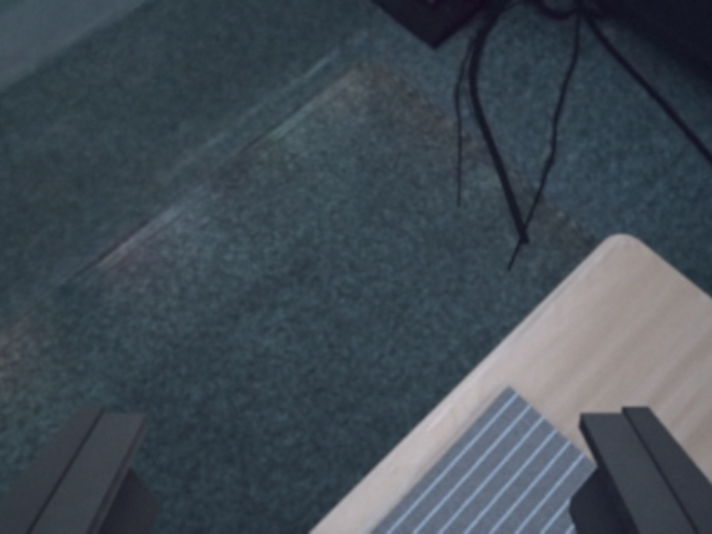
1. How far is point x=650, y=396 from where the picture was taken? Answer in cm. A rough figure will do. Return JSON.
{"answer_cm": 56}
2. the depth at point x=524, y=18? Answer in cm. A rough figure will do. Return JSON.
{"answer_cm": 159}
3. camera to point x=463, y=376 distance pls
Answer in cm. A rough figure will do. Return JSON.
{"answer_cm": 126}
